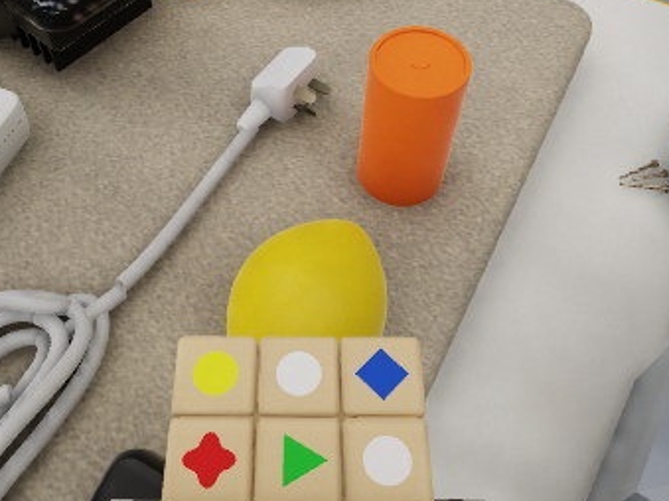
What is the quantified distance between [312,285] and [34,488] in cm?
14.8

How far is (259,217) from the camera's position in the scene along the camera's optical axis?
38.9 cm

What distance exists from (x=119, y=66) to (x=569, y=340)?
1.031 ft

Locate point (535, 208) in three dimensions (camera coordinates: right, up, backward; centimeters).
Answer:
(12.6, 2.8, -45.8)

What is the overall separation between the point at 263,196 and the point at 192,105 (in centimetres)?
8.1

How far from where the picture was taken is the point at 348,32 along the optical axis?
467 millimetres

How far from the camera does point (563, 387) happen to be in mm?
398

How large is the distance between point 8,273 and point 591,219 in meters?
0.338

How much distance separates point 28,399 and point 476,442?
21.6 centimetres

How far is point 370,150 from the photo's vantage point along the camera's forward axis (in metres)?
0.370

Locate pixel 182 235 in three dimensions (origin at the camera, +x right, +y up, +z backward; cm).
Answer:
(-8.1, 0.8, -38.1)

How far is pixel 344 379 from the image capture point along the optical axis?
0.169m

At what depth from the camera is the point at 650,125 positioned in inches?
19.59

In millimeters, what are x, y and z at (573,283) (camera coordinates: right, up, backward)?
(139, -18, -431)

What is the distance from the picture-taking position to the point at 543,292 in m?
0.427

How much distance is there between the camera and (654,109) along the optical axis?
1.658 ft

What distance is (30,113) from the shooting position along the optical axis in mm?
421
